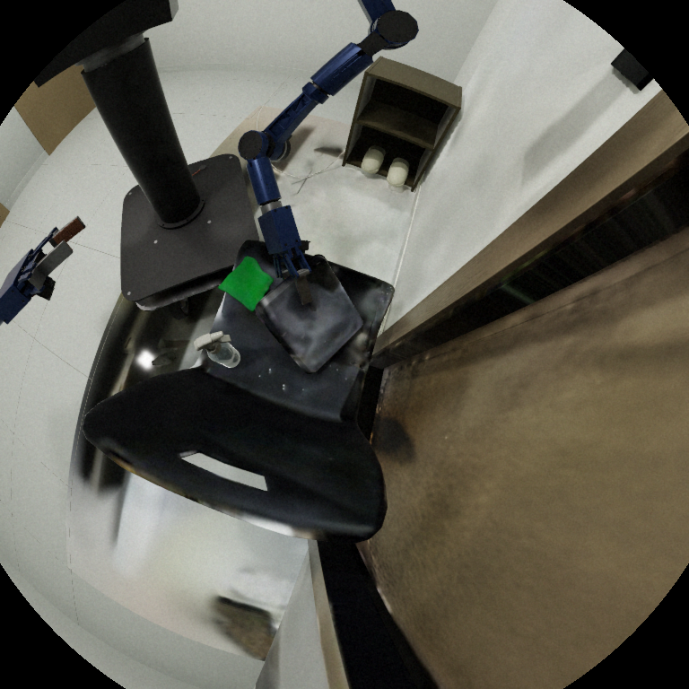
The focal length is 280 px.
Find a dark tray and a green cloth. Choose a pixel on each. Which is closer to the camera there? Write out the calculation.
Dark tray: pixel (307, 327), depth ≈ 59.7 cm
Green cloth: pixel (249, 286), depth ≈ 65.9 cm
Compare the depths: 59.7 < 65.9
Answer: dark tray
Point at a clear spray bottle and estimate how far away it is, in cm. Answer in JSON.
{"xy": [231, 357], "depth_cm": 55.9}
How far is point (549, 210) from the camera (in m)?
0.26
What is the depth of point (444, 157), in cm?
99.1
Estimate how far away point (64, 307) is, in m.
0.95
